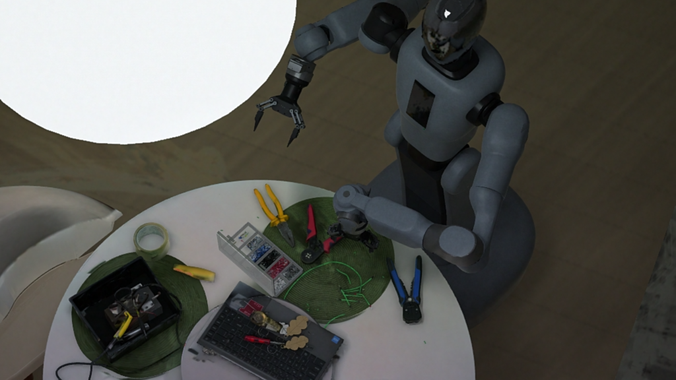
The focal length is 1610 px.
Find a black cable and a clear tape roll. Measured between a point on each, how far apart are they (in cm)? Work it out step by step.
Black cable: at (142, 328), depth ≈ 429.0 cm
Clear tape roll: at (151, 255), depth ≈ 446.8 cm
Difference across the image ≈ 18.6 cm
Depth difference = 446.8 − 429.0 = 17.8 cm
Straight-line distance = √(difference across the image² + depth difference²) = √(18.6² + 17.8²) = 25.7 cm
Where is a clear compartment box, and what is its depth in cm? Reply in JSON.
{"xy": [254, 272], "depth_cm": 438.9}
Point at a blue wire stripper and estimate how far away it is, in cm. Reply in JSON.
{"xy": [407, 307], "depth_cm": 442.3}
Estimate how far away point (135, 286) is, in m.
4.387
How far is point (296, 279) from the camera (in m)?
4.485
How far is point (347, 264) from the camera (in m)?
4.509
